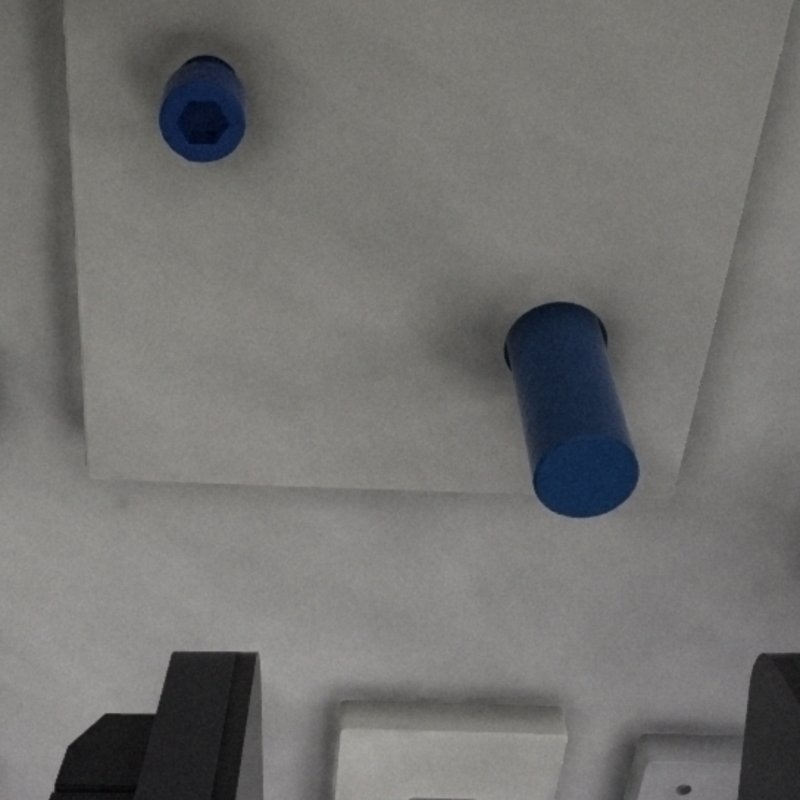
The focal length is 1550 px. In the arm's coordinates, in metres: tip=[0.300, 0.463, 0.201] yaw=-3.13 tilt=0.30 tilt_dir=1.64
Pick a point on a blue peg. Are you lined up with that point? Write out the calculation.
Blue peg: at (571, 480)
Going straight down, the gripper lands at: (415, 91)
Offset right in the picture ≈ 0.022 m
Offset up in the picture ≈ -0.045 m
Picture right, in the arm's axes = (cos(yaw), sin(yaw)) = (cos(-3.13), sin(-3.13)) = (-1.000, -0.012)
Picture up, in the arm's axes = (-sin(yaw), cos(yaw)) = (0.012, -1.000)
Move = offset right × picture right + offset up × picture up = 0.022 × (-1.000, -0.012) + (-0.045) × (0.012, -1.000) = (-0.023, 0.045) m
Goal = tip + move = (0.300, 0.463) + (-0.023, 0.045) = (0.277, 0.508) m
Length of the move = √((-0.023)² + 0.045²) = 0.051 m
Lined up (within 0.02 m)? 0.051 ≥ 0.02, so no
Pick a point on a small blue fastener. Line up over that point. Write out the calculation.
Small blue fastener: at (193, 128)
Going straight down, the gripper lands at: (415, 91)
Offset right in the picture ≈ -0.032 m
Offset up in the picture ≈ -0.002 m
Picture right, in the arm's axes = (cos(yaw), sin(yaw)) = (cos(-3.13), sin(-3.13)) = (-1.000, -0.012)
Picture up, in the arm's axes = (-sin(yaw), cos(yaw)) = (0.012, -1.000)
Move = offset right × picture right + offset up × picture up = -0.032 × (-1.000, -0.012) + (-0.002) × (0.012, -1.000) = (0.032, 0.002) m
Goal = tip + move = (0.300, 0.463) + (0.032, 0.002) = (0.332, 0.465) m
Length of the move = √(0.032² + 0.002²) = 0.032 m
Lined up to begin with (within 0.02 m)? 0.032 ≥ 0.02, so no
